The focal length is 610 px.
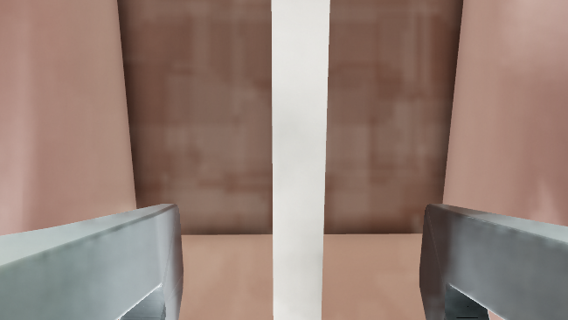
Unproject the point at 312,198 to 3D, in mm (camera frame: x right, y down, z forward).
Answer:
(3, 4, 66)

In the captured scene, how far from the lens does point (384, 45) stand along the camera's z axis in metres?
0.166

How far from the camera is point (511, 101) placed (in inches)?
5.08

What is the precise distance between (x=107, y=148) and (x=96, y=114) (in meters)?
0.012

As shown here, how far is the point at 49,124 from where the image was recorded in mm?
113

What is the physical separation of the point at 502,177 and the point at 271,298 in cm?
6.4

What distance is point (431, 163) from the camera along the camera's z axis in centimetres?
17.9

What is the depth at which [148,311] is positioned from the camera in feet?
0.271

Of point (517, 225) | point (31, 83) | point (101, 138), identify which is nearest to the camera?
point (517, 225)

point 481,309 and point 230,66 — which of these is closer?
point 481,309

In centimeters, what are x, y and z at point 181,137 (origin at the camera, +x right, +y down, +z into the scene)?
(-3.0, -0.6, 17.5)

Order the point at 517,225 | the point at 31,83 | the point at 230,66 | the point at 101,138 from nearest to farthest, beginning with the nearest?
the point at 517,225 → the point at 31,83 → the point at 101,138 → the point at 230,66

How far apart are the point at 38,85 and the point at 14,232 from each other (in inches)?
1.05

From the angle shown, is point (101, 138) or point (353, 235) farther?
point (353, 235)

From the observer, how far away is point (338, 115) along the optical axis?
0.173m

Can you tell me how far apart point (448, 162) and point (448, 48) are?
3.3cm

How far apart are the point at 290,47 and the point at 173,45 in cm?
11.1

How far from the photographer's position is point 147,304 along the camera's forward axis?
0.083m

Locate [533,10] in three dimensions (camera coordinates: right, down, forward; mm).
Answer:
(48, -29, 118)

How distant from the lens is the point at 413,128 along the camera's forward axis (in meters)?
0.175

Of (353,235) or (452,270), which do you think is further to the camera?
(353,235)

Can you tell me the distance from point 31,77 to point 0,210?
0.025 m

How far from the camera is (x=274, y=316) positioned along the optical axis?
0.235 feet
